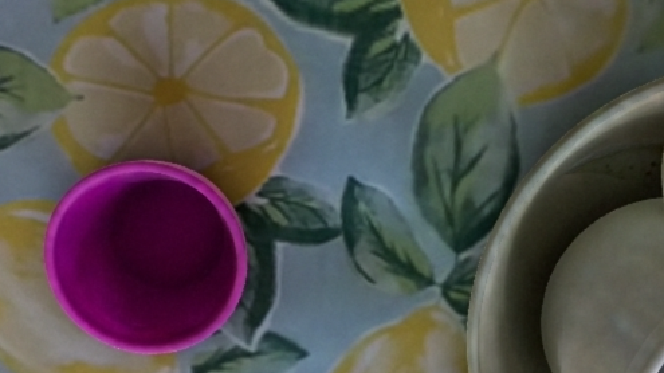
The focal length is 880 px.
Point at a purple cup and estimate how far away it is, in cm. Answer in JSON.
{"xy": [160, 228], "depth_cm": 28.9}
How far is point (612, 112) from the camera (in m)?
0.225
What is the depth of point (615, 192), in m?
0.291
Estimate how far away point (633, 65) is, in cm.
28.8
